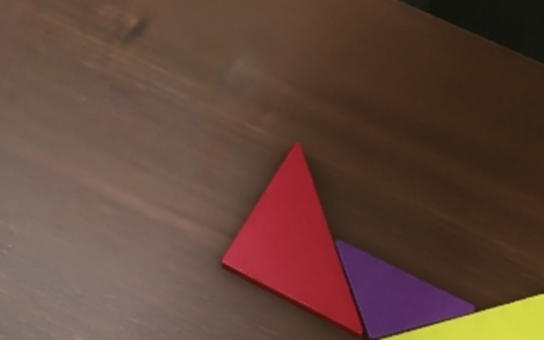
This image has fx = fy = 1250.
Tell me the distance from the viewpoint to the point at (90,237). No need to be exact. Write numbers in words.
Seventy-four centimetres

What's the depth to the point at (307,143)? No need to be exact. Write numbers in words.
Seventy-seven centimetres

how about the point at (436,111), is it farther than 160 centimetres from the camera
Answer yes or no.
No

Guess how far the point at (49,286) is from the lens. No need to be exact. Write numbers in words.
Seventy-two centimetres

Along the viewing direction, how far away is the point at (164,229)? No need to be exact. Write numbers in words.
Seventy-four centimetres

